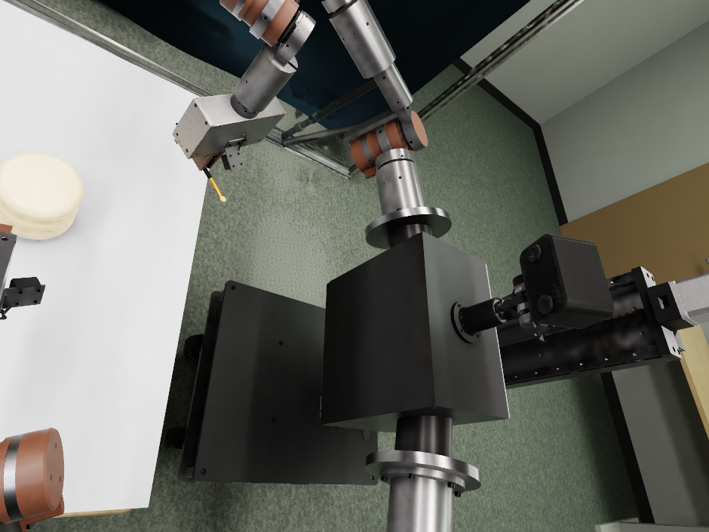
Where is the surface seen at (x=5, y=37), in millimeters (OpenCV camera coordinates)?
(-602, -395, 728)

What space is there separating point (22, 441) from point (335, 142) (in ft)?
6.858

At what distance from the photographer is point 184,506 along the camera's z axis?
1221mm

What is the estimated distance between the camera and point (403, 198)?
0.840 metres

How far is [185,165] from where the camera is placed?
0.868m

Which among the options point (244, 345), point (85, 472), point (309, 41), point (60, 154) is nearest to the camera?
point (85, 472)

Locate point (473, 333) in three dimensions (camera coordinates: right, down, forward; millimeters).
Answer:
(191, 108, 691)

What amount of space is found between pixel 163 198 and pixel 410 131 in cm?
50.5

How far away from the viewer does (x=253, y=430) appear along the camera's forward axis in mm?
1022

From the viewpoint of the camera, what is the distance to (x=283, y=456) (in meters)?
1.046

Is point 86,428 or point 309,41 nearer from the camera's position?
point 86,428

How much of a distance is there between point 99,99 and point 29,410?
1.822ft

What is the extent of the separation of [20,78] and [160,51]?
1.163 m

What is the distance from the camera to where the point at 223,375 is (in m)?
1.021

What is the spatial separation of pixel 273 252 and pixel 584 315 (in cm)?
135.6

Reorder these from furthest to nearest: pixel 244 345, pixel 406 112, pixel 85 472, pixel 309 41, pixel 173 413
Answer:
pixel 309 41 > pixel 173 413 > pixel 244 345 > pixel 406 112 > pixel 85 472

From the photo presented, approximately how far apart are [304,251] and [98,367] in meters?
1.220

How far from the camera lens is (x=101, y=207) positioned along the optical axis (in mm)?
732

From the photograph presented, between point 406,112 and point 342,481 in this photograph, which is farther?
point 342,481

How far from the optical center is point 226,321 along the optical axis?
1.073m

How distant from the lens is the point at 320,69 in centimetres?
191.1

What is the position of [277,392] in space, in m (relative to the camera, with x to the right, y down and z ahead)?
(-0.195, 0.322, 1.096)
